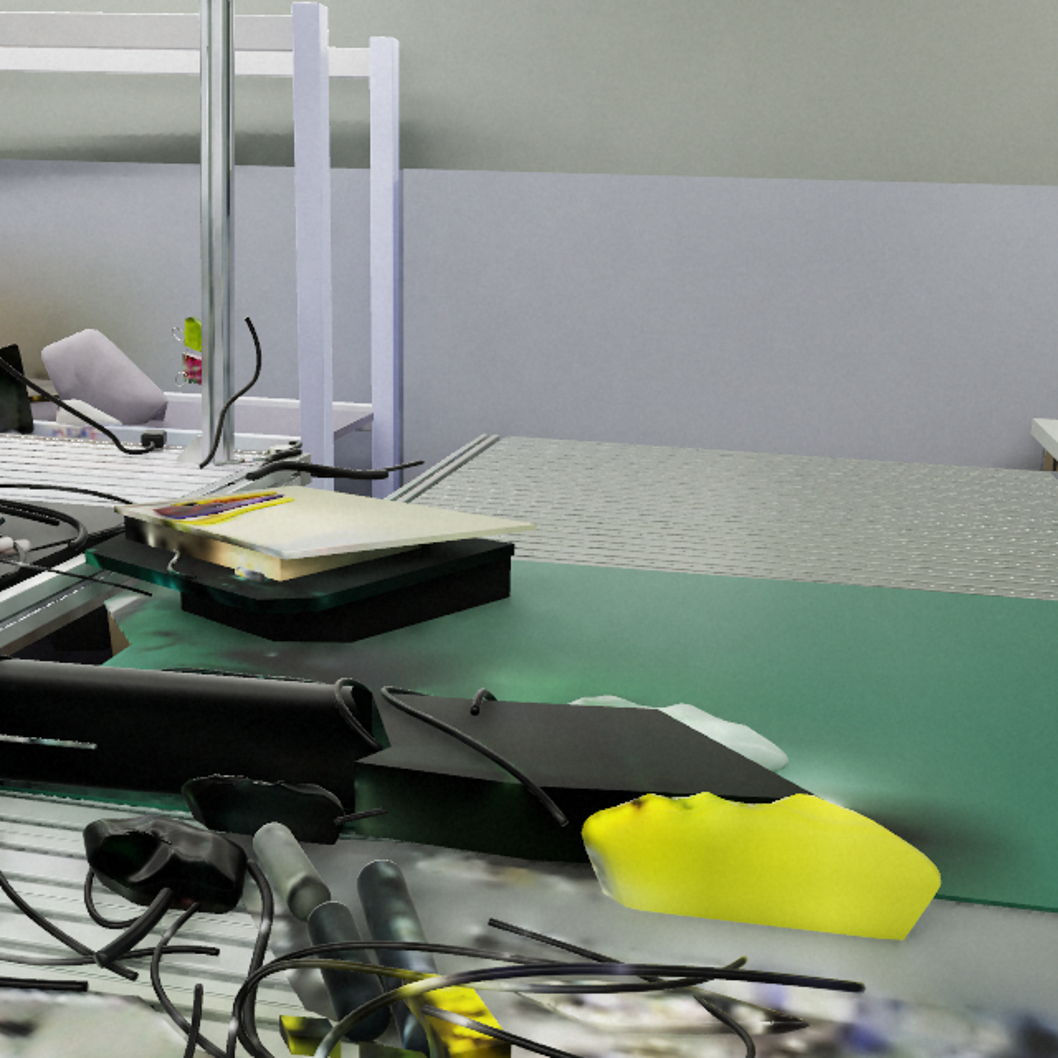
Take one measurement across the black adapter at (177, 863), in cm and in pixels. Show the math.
Physical size: about 9.2 cm
Endpoints: (85, 854), (246, 871)
Size in the image = sqrt((246 - 85)^2 + (871 - 854)^2) = 162 px
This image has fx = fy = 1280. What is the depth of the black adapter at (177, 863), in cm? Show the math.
Depth = focal length * physical size / size in the image = 1280 * 9.2 / 162 = 72.7 cm
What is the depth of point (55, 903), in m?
0.692
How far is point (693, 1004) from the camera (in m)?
0.603
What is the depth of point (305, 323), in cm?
235.3
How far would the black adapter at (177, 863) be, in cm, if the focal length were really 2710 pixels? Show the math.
Depth = focal length * physical size / size in the image = 2710 * 9.2 / 162 = 153.9 cm
